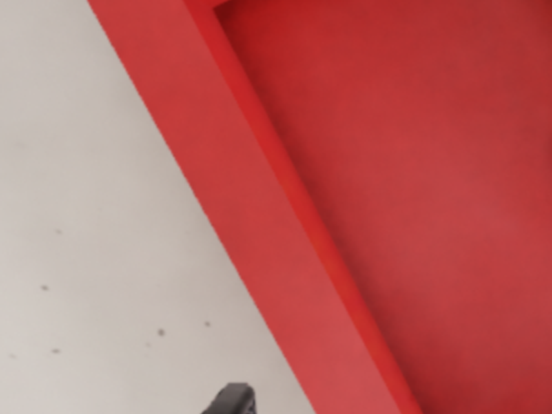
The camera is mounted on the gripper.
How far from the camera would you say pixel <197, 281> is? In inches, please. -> 10.0 in.
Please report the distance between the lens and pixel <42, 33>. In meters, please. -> 0.242 m.
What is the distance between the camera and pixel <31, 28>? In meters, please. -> 0.242 m.
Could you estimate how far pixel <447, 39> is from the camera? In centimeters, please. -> 22.6 cm.
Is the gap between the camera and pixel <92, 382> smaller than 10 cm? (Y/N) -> N.
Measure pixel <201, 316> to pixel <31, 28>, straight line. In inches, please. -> 4.6 in.
